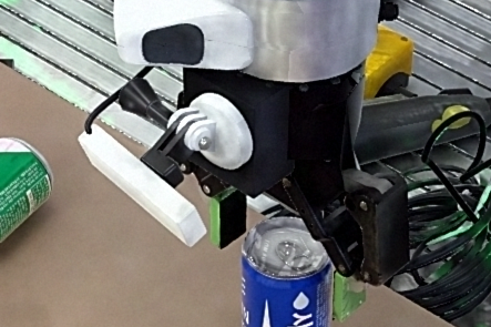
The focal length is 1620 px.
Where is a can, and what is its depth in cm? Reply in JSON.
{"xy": [286, 323], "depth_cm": 93.6}
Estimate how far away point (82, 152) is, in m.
1.178
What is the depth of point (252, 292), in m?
0.929
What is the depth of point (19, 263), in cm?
109.3
